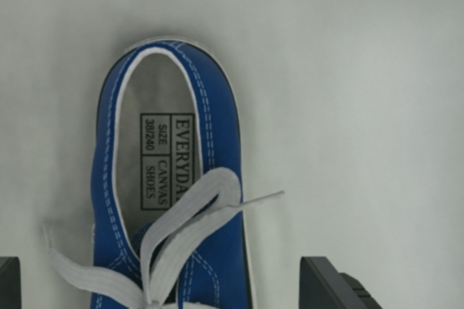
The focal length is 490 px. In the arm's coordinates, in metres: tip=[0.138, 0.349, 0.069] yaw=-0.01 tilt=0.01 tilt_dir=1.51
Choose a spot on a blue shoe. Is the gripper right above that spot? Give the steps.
Blue shoe: at (179, 262)
Going straight down, the gripper lands at: (161, 256)
Error right in the image ≈ 0.006 m
Error up in the image ≈ -0.003 m
Image right, in the arm's axes = (cos(yaw), sin(yaw)) = (cos(-0.01), sin(-0.01)) = (1.000, -0.010)
Image up, in the arm's axes = (-sin(yaw), cos(yaw)) = (0.010, 1.000)
Move = error right × image right + error up × image up = 0.006 × (1.000, -0.010) + (-0.003) × (0.010, 1.000) = (0.006, -0.003) m
Goal = tip + move = (0.138, 0.349) + (0.006, -0.003) = (0.144, 0.346) m
Length of the move = √(0.006² + (-0.003)²) = 0.007 m
Lined up (within 0.02 m)? 0.007 < 0.02, so yes
